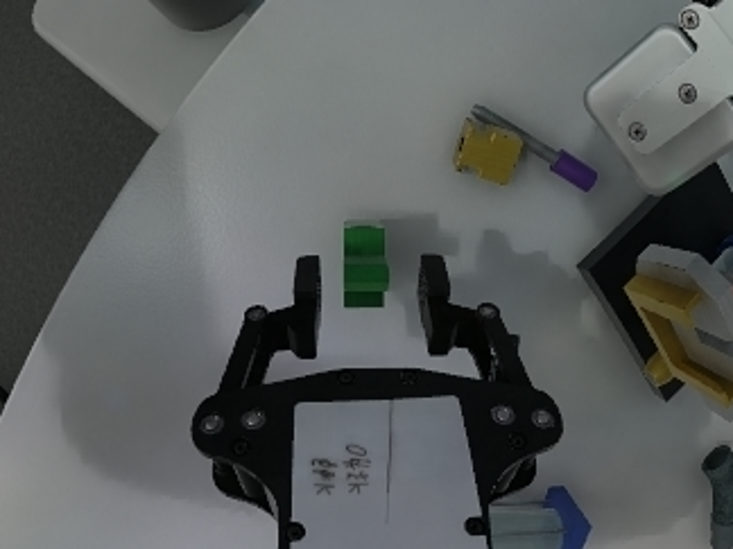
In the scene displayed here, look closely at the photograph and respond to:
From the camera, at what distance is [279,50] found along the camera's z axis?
230 millimetres

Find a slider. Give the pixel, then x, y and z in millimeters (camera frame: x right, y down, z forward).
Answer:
(492, 154), at (61, -57, 221)

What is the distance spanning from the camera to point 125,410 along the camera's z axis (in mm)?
260

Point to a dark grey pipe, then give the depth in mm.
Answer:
[722, 500], 269 mm

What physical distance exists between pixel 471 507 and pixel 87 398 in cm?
25.8

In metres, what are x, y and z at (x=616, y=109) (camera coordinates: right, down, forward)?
(0.076, -0.049, 0.127)

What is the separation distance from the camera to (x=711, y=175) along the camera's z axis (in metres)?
0.231

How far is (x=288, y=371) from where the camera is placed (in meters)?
0.259

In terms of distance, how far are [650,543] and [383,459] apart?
1.128 feet

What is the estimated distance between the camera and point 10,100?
2.945 feet

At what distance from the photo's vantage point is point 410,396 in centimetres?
11.6

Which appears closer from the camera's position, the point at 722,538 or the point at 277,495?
the point at 277,495

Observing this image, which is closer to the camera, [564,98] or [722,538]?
[564,98]

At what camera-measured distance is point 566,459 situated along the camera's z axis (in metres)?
0.277

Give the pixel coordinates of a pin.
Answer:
(564,166)

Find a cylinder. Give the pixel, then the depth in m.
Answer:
(564, 532), 0.241 m

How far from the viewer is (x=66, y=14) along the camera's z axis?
636 mm

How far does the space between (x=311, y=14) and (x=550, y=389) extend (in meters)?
0.251

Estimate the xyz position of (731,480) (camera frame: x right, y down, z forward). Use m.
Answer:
(0.269, 0.153, 0.262)

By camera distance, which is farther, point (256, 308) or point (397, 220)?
point (397, 220)

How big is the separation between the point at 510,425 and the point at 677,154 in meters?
0.092

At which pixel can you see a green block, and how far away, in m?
(372,265), 0.168 m
